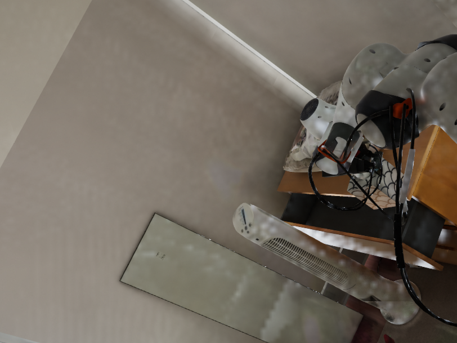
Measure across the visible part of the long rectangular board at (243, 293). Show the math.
Real span ≈ 34.3 cm
Edge pixels: (228, 326), (258, 263)
Span in the image = √((258 - 228)² + (326 - 263)²) = 70 px
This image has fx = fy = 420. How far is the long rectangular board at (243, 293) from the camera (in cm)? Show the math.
Depth = focal length × real span / span in the image = 420 × 34.3 / 70 = 205.8 cm
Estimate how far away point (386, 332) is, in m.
2.160
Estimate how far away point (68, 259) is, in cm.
179.6
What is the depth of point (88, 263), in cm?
183.4
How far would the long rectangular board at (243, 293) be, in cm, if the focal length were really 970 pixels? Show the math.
Depth = focal length × real span / span in the image = 970 × 34.3 / 70 = 475.3 cm
